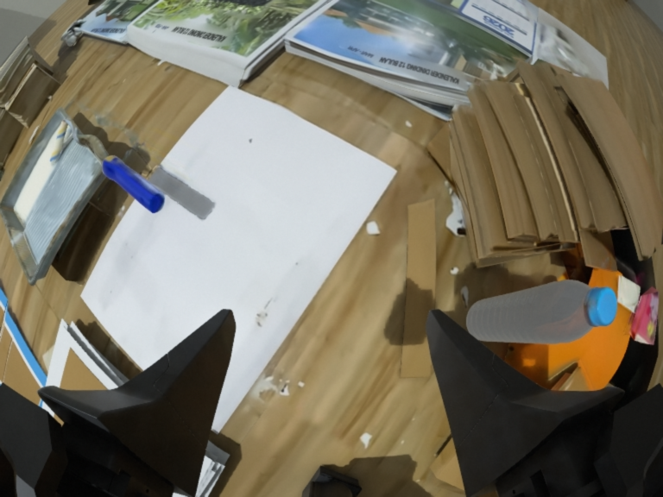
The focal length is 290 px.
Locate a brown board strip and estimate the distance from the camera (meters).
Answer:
(417,215), 0.396 meters

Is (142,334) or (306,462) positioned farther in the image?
(142,334)

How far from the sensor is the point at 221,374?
9.6 centimetres

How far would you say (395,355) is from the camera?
1.183 ft

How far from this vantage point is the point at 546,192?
236 mm

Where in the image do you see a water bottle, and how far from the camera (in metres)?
(509,323), 0.252 metres

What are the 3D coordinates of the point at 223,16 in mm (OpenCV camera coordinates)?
(-241, -516, 462)

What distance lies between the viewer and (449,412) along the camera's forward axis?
0.285 feet

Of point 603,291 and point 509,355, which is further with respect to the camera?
point 509,355

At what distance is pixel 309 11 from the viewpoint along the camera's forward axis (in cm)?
45.6

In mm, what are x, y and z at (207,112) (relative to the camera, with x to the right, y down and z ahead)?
(-219, -240, 437)

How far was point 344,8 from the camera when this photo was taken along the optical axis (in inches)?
18.19

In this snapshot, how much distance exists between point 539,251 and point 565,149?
13.2 centimetres

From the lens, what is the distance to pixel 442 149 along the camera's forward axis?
0.41 metres

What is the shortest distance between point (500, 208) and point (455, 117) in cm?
12.9

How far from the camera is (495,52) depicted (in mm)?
432

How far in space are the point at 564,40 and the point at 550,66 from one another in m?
0.61

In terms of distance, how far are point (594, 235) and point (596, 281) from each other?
0.376 ft

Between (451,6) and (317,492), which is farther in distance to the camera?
(451,6)
